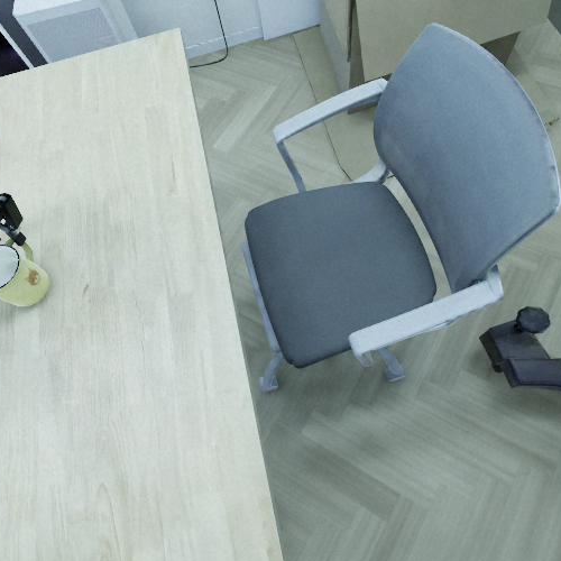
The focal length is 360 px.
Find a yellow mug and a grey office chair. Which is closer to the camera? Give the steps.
Yellow mug: pixel (0, 281), depth ~ 70.6 cm
Grey office chair: pixel (348, 248), depth ~ 94.4 cm
Compare the depths: 70.6 < 94.4
Closer to the camera: yellow mug
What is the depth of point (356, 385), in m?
1.276
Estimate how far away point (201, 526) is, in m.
0.551
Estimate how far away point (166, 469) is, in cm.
58.4
